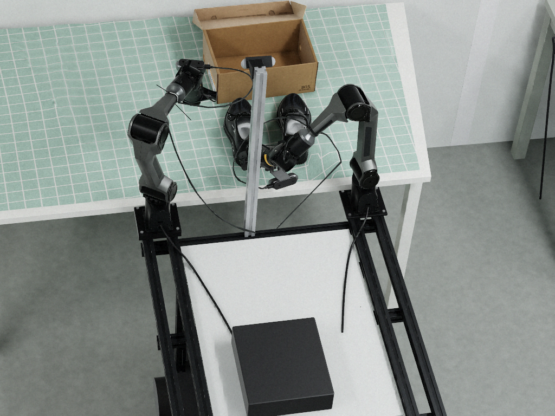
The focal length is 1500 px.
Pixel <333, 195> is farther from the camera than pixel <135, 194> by 107 cm.
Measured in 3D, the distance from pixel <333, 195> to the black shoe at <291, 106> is 93 cm.
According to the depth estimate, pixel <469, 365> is 499 cm from the camera.
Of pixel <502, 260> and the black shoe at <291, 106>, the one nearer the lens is the black shoe at <291, 106>.
